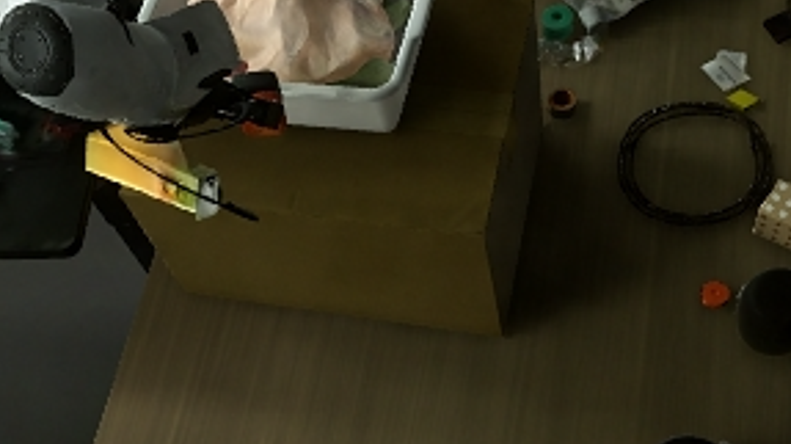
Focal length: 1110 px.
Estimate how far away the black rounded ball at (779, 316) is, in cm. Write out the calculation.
Actual size ~ 10.7 cm
Endpoints: (779, 268), (779, 355)
Size in pixels = 355 - 268 = 87 px
Depth = focal length * actual size / size in pixels = 1110 * 10.7 / 87 = 136.5 cm
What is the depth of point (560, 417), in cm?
142.3
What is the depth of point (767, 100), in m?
1.58
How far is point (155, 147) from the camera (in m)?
1.00
